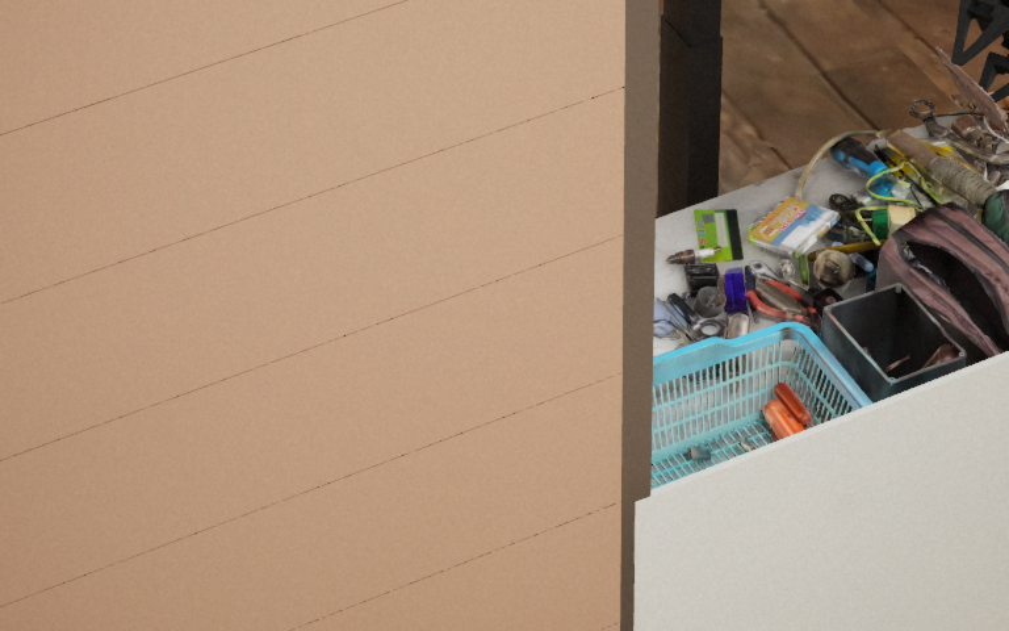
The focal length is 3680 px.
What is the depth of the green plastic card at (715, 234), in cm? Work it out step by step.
Real size ≈ 5.0 cm
Endpoints: (697, 237), (739, 231)
Size in the image = √((739 - 697)² + (237 - 231)²) = 42 px
Depth = focal length × real size / size in the image = 3680 × 5.0 / 42 = 438.1 cm
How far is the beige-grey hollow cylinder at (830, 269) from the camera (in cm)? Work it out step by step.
Real size ≈ 4.8 cm
Endpoints: (813, 265), (853, 276)
Size in the image = √((853 - 813)² + (276 - 265)²) = 41 px
Depth = focal length × real size / size in the image = 3680 × 4.8 / 41 = 430.8 cm
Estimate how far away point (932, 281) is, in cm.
403.1
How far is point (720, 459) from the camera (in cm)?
401.3
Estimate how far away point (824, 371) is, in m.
3.98
